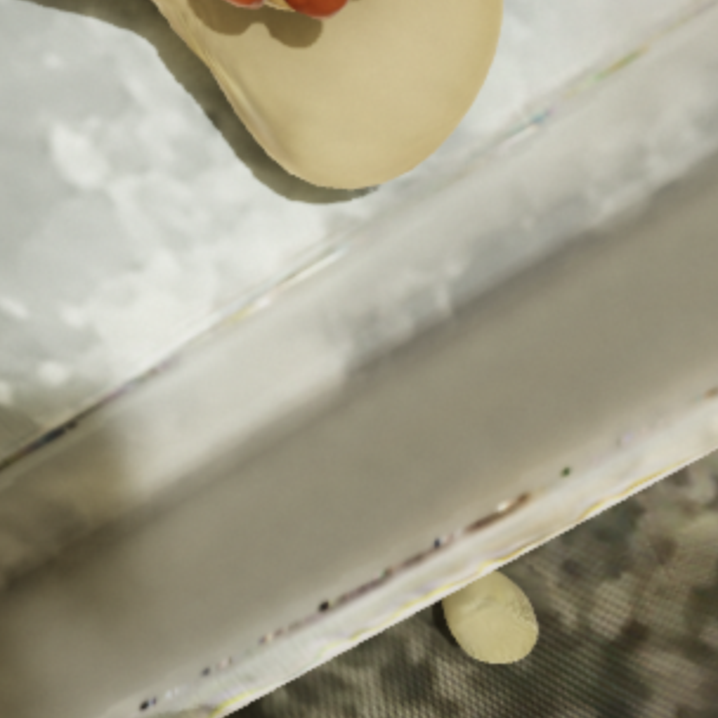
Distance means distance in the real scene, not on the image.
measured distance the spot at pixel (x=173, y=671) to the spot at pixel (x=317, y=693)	5.5 cm
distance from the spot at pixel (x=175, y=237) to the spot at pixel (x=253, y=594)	4.9 cm
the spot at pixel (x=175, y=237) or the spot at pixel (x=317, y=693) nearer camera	The spot at pixel (x=175, y=237)
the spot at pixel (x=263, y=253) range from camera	17.6 cm
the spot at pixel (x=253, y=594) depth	16.7 cm
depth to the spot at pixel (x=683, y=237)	16.3 cm
